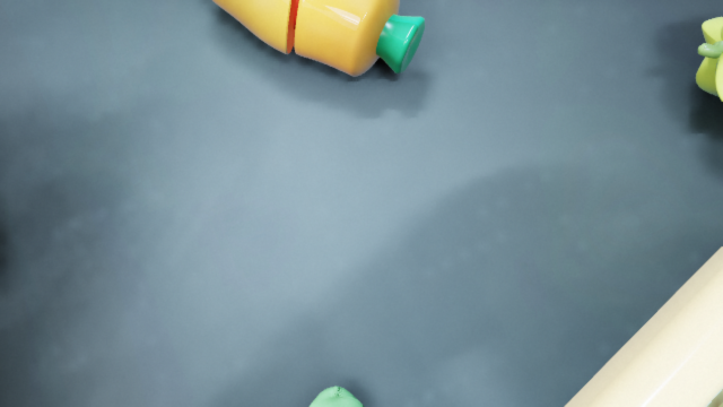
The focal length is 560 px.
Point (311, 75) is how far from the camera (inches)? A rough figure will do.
Somewhere near 8 inches.
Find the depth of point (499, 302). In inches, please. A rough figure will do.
I'd estimate 7 inches.
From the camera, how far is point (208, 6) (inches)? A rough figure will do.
I'd say 8 inches.
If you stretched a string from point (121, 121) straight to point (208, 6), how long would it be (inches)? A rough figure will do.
Around 2 inches.
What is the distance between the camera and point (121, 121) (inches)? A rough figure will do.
Its depth is about 8 inches.
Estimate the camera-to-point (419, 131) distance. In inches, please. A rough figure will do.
8 inches.
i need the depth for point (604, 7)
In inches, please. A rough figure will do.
Point (604, 7) sits about 8 inches away.
